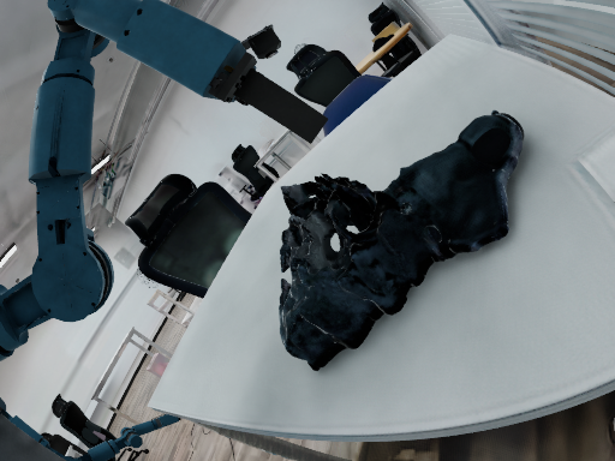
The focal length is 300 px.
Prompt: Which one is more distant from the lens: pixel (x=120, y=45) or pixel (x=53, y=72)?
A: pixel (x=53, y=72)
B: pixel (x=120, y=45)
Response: A

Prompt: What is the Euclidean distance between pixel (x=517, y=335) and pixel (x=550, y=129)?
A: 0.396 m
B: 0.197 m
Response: B

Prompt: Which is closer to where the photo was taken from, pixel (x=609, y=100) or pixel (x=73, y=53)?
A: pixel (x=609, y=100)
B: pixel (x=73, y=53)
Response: A

